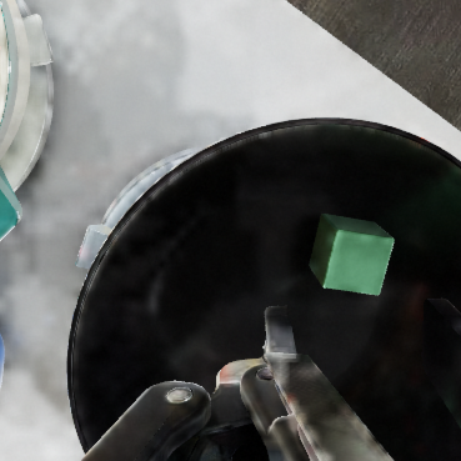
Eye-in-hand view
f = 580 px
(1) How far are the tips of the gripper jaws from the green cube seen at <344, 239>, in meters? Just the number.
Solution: 0.068
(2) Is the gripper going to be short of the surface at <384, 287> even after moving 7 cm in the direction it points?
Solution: Yes.
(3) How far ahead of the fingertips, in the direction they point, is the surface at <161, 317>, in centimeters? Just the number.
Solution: 7.9
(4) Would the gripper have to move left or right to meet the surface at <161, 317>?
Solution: left
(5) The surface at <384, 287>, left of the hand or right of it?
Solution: right
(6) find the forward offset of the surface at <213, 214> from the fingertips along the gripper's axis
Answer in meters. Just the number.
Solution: 0.084
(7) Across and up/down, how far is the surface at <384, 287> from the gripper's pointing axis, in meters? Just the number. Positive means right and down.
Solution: 0.033, 0.023
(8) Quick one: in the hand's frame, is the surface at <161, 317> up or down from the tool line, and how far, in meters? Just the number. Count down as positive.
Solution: 0.029
